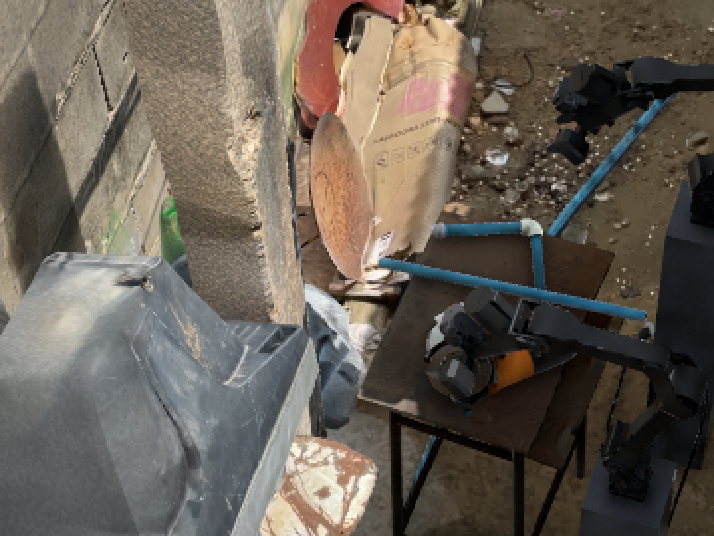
Looking at this photo, would you say the bulky grey tapered casing at 133,411 is nearer to the camera than the rusty round metal disc at 350,199? Answer yes or no.
yes

Estimate how far from the lens the long blue pipe at 627,312 is. A rough figure will do.
3.7 m

i need the depth for the point at 92,284
A rough figure will do.
3.1 m

Which is further off, the point at 576,259 or the point at 183,509?
the point at 576,259

What's the depth to the point at 235,328? A rough figure will do.
3.4 m

How much distance separates the camera from the point at 544,427? A rough figure will do.
3.8 m

What is the direct line distance between the point at 558,475 and the bulky grey tapered casing at 133,411? A rough figure will do.
1.5 m

Compute the depth of the point at 558,475 in camera coordinates. A rough figure will do.
4.3 m

